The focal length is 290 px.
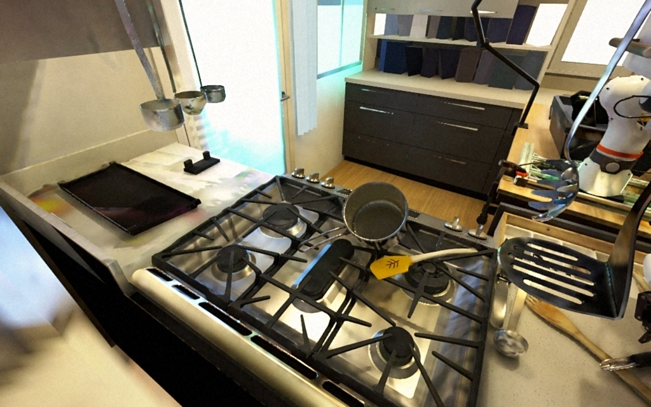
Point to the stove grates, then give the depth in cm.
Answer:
(477,367), 52.3 cm

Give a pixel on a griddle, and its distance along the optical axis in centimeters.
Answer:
[140,197], 101.2 centimeters

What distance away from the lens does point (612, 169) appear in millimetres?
998

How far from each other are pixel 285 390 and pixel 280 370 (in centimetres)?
4.1

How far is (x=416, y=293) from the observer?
2.153 feet

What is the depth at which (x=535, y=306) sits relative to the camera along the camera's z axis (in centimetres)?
68.0

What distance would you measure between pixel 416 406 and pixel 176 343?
0.525m

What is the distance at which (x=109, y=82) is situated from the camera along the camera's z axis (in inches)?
44.59

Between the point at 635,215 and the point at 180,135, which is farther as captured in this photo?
the point at 180,135

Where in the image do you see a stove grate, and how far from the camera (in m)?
[307, 352], 0.541 m

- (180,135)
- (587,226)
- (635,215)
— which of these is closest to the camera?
(635,215)

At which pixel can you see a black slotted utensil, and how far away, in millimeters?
(607, 275), 238 millimeters

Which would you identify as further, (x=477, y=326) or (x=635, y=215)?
(x=477, y=326)

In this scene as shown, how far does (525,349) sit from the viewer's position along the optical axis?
556mm

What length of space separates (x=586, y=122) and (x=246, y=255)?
1453 millimetres

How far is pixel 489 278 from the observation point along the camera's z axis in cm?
69.5

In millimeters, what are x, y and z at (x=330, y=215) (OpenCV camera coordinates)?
(17, 36, 892)

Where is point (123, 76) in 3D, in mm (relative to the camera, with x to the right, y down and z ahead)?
(-819, -513, 1165)

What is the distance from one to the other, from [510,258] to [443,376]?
0.428 meters

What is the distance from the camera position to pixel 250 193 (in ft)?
3.232

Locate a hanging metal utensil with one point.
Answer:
(161, 117)

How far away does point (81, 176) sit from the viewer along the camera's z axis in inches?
44.56
